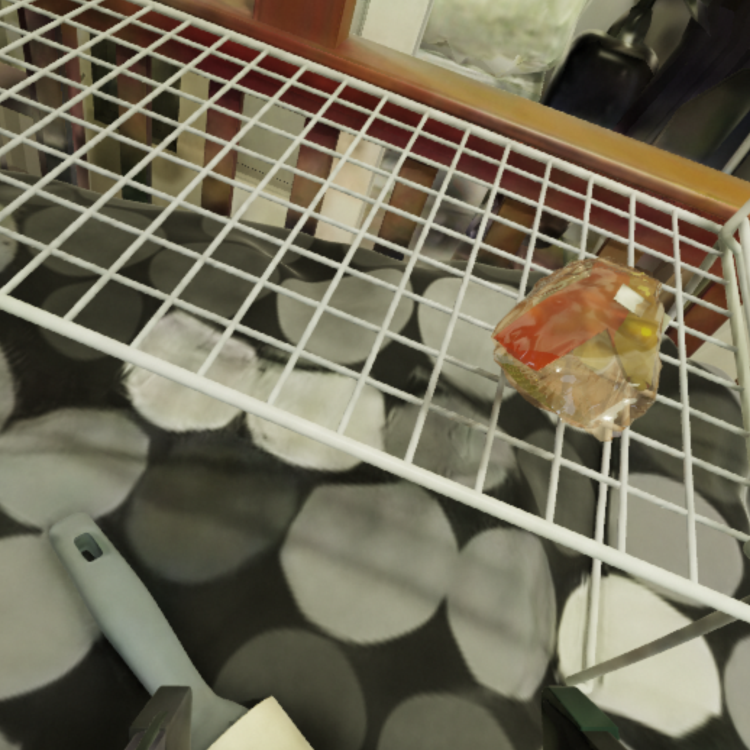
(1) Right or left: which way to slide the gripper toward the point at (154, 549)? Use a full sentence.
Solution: To center on the point at (154, 549), the arm must translate left.
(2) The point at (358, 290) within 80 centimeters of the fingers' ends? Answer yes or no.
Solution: Yes
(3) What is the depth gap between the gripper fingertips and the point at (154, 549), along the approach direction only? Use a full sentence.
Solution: Projected onto the approach axis, the distance from the fingertips to the point at (154, 549) comes to 19.0 centimeters.
